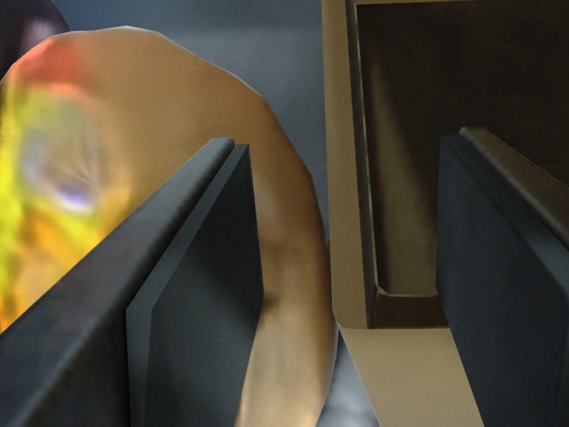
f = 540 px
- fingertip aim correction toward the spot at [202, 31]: 59 mm to the left, 22 mm up.
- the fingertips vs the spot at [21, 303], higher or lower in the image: Higher.
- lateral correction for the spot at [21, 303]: Left.
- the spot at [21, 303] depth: 129 mm.
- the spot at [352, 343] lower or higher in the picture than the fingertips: Lower.
